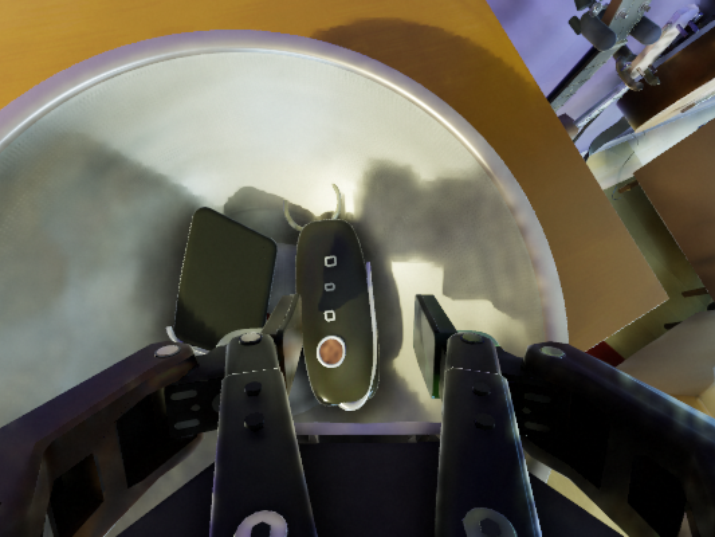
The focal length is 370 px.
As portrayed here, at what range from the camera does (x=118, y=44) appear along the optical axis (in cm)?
20.1

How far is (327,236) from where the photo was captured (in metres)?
0.173

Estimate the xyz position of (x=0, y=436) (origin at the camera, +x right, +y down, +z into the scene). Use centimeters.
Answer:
(-5.9, 2.8, 5.9)

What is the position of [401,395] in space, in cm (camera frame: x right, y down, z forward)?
(2.0, 5.8, 17.0)

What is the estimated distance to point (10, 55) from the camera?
0.186 metres

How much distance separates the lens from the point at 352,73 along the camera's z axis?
140 mm

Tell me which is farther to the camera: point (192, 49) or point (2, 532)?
point (192, 49)

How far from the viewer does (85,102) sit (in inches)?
4.67

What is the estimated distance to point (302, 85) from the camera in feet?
0.488

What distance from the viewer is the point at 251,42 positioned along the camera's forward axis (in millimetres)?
130

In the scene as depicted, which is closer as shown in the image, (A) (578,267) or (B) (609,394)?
(B) (609,394)

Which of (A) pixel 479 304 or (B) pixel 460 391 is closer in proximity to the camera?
(B) pixel 460 391

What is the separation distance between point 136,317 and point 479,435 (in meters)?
0.153

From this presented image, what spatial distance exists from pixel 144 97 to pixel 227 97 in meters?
0.030

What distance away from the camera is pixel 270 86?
148 millimetres

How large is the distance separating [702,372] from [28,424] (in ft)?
6.138

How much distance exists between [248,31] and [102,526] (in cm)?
14.8
